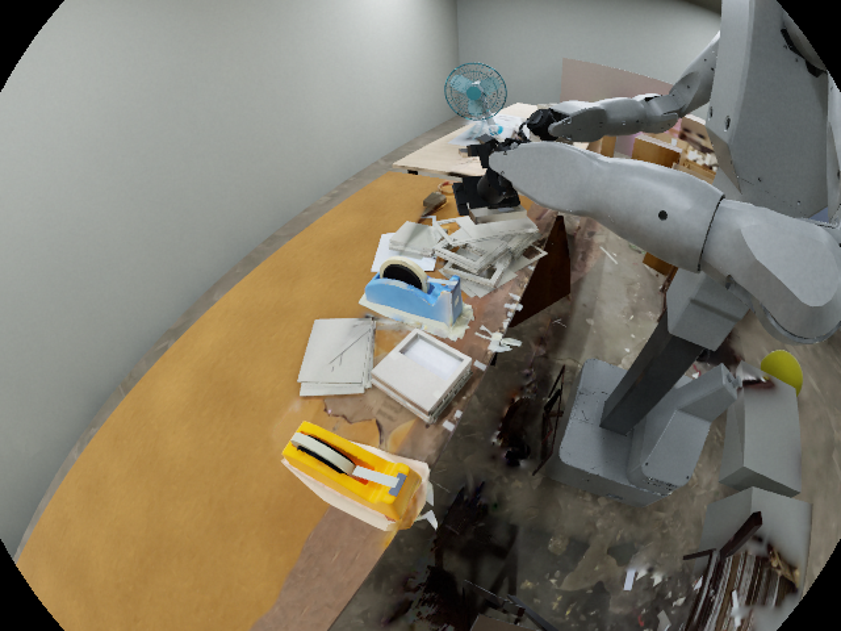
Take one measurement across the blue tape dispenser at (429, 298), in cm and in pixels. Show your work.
Physical span ≈ 21.7 cm
Edge pixels: (373, 277), (472, 315)
Apparent span = √((472 - 373)² + (315 - 277)²) = 106 px
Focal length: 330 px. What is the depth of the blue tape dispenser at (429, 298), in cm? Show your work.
Distance = focal length × physical span / apparent span = 330 × 21.7 / 106 = 67.6 cm
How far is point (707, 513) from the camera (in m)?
0.870
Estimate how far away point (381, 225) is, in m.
0.911
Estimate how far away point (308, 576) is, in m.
0.331
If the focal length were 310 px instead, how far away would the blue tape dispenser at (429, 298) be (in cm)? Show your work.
Distance = focal length × physical span / apparent span = 310 × 21.7 / 106 = 63.5 cm
